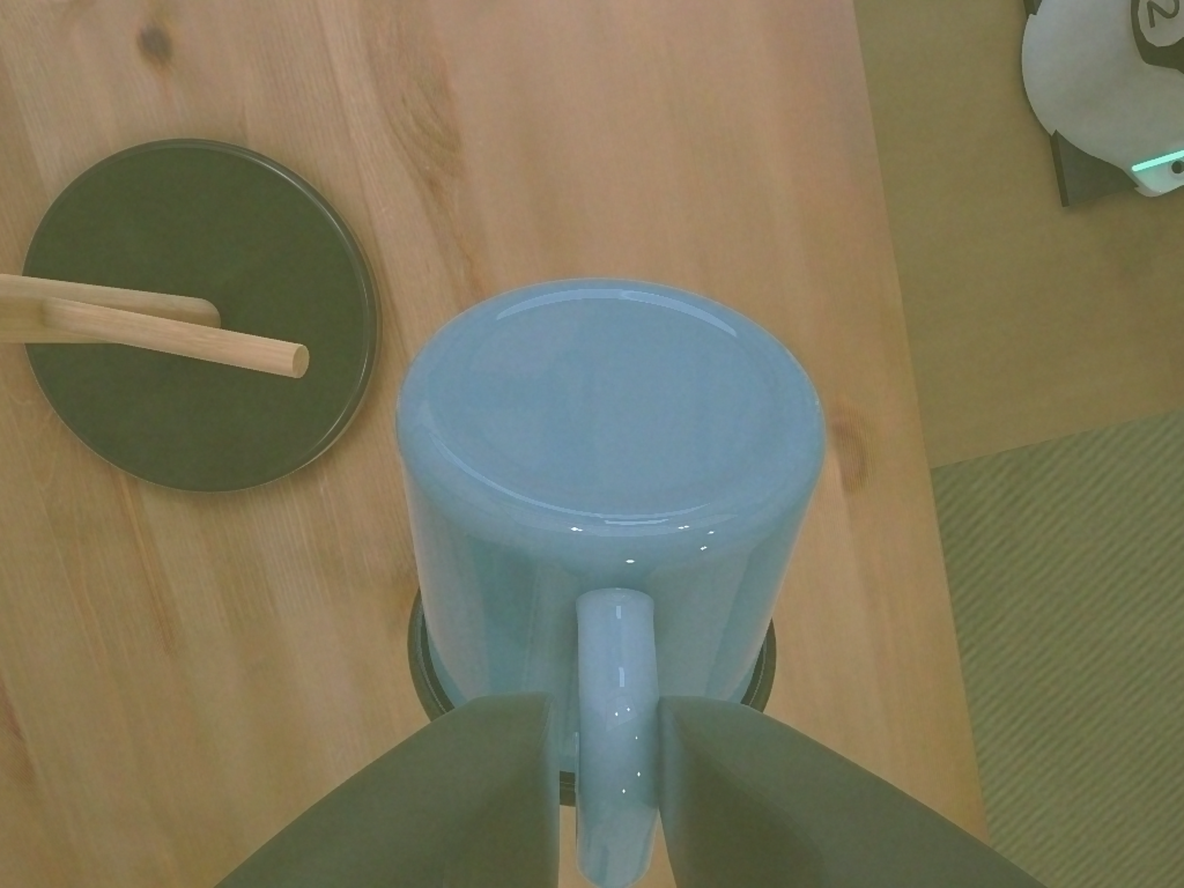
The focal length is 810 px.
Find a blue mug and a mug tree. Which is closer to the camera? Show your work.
Blue mug: pixel (615, 467), depth ≈ 13.4 cm
Mug tree: pixel (148, 258), depth ≈ 35.3 cm
Compare the depths: 13.4 < 35.3
Closer to the camera: blue mug
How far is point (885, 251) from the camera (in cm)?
37.8
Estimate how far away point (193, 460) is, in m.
0.366
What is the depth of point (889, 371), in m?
0.387
